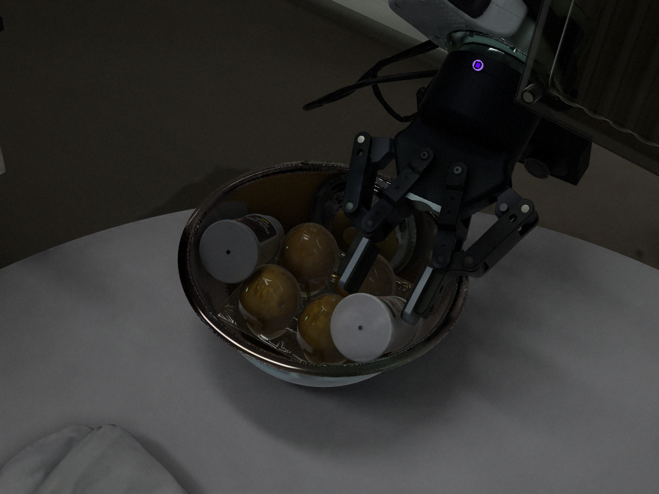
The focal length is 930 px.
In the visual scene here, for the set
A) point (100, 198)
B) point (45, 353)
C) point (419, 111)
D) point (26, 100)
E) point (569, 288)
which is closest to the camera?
point (419, 111)

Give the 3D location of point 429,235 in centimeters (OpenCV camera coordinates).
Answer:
(7.3, -0.8, 68.8)

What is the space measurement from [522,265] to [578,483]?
0.652ft

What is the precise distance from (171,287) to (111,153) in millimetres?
1233

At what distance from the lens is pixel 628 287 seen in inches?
29.95

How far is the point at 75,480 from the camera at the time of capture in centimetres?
55.4

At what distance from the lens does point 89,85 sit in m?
2.023

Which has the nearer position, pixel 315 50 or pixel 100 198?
pixel 100 198

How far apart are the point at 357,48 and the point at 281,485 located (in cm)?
173.1

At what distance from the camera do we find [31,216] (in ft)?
5.725

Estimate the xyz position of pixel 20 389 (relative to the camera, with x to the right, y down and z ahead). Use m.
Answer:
(-0.211, 0.097, 0.639)

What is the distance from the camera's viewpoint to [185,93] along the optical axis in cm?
203.8

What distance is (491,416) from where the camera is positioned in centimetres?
66.1

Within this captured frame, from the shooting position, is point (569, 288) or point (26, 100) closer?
point (569, 288)

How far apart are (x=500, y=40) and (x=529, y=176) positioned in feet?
4.651

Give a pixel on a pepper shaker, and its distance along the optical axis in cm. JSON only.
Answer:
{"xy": [242, 243], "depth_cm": 63.5}

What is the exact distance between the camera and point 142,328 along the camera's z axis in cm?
68.5

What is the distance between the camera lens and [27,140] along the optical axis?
188.5 centimetres
